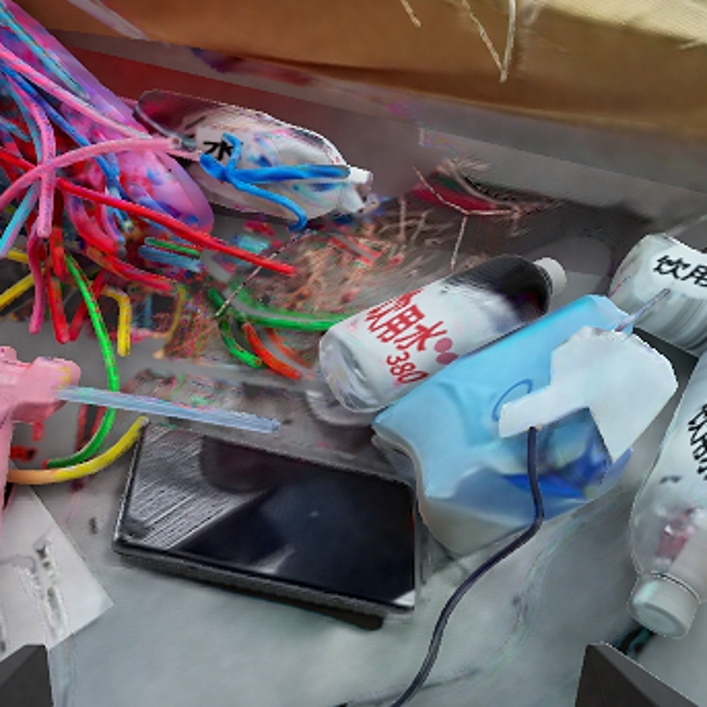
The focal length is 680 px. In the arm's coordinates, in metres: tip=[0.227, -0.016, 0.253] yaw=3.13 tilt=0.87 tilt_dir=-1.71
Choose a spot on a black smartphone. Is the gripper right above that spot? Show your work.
Black smartphone: pixel (275, 491)
Spot straight below the gripper: below the picture
Offset right in the picture: about 0.017 m
Offset up in the picture: about 0.106 m
Picture right, in the arm's axes = (cos(yaw), sin(yaw)) = (cos(3.13), sin(3.13)) = (-1.000, 0.012)
Picture up, in the arm's axes = (-sin(yaw), cos(yaw)) = (-0.012, -1.000)
Move = offset right * picture right + offset up * picture up = 0.017 * (-1.000, 0.012) + 0.106 * (-0.012, -1.000) = (-0.018, -0.106) m
Target = tip + move = (0.227, -0.016) + (-0.018, -0.106) = (0.209, -0.122) m
Length of the move = sqrt((-0.018)^2 + (-0.106)^2) = 0.108 m
Lined up (within 0.02 m)? 0.108 >= 0.02, so no
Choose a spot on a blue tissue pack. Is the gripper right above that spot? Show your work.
Blue tissue pack: pixel (594, 394)
Spot straight below the gripper: below the picture
Offset right in the picture: about 0.173 m
Offset up in the picture: about 0.149 m
Picture right, in the arm's axes = (cos(yaw), sin(yaw)) = (cos(3.13), sin(3.13)) = (-1.000, 0.012)
Picture up, in the arm's axes = (-sin(yaw), cos(yaw)) = (-0.012, -1.000)
Move = offset right * picture right + offset up * picture up = 0.173 * (-1.000, 0.012) + 0.149 * (-0.012, -1.000) = (-0.175, -0.147) m
Target = tip + move = (0.227, -0.016) + (-0.175, -0.147) = (0.052, -0.163) m
Length of the move = sqrt((-0.175)^2 + (-0.147)^2) = 0.229 m
Lined up (within 0.02 m)? 0.229 >= 0.02, so no
